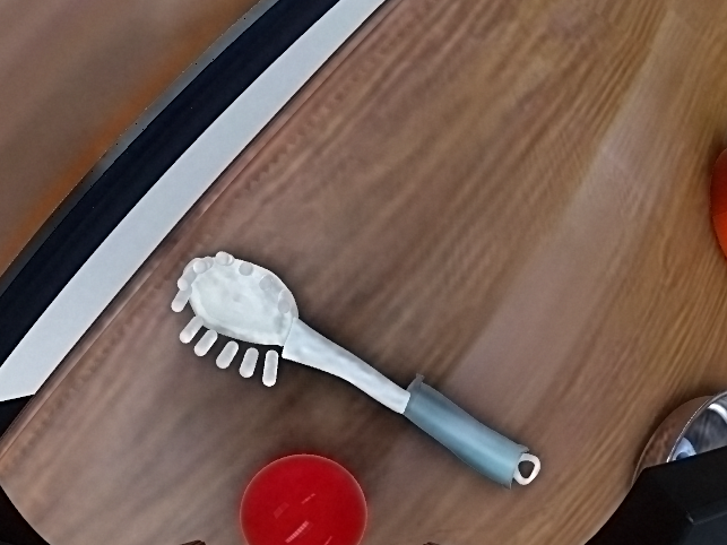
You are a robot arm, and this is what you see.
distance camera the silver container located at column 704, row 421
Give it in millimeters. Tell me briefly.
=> Roughly 213 mm.
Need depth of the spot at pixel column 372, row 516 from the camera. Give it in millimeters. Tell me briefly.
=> About 191 mm.
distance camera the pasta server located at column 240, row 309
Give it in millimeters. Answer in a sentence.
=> It's 188 mm away.
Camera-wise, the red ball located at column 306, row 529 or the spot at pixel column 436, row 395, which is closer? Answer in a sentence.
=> The red ball located at column 306, row 529 is the nearer one.
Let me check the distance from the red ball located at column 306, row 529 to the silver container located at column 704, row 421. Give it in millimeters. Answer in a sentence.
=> I'd say 208 mm.
